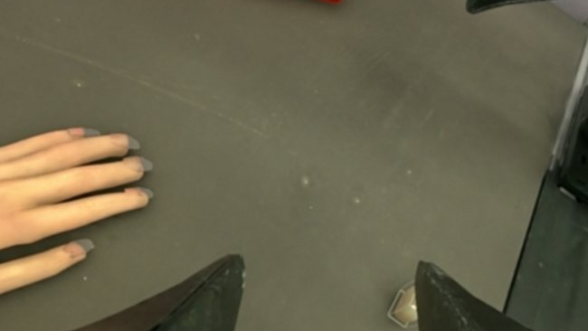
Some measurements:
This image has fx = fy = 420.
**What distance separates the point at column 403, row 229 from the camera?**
14.3 inches

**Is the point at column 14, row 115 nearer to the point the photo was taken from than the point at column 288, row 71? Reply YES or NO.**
YES

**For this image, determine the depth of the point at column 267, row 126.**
15.1 inches

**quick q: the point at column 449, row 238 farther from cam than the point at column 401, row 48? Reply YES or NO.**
NO

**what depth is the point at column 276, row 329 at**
11.6 inches

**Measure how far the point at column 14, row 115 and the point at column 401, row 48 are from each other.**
15.0 inches

